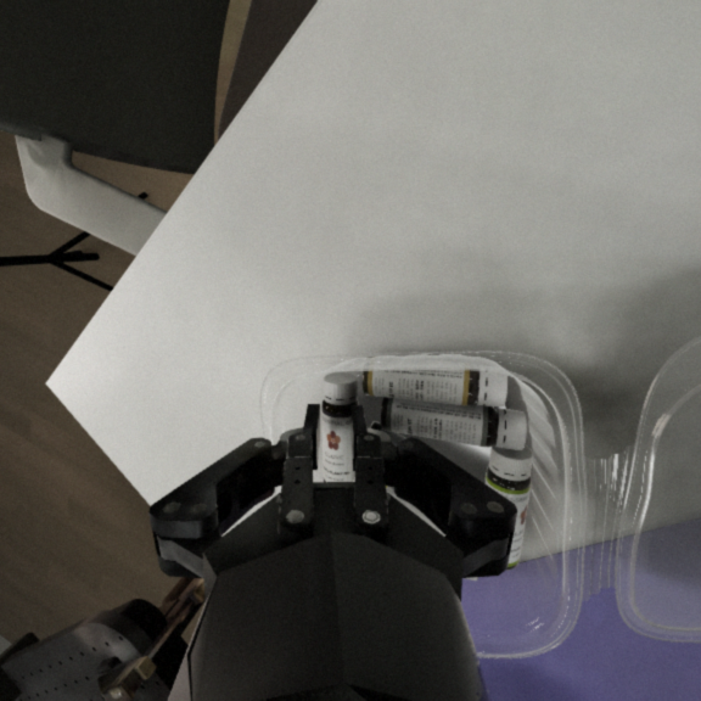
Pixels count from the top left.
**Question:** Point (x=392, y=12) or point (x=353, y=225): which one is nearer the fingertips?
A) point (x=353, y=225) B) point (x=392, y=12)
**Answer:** A

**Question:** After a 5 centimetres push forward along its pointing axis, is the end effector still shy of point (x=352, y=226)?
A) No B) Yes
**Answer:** A

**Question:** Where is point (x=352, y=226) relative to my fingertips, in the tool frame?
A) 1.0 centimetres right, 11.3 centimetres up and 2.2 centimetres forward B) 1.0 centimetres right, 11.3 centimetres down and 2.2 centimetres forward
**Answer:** A

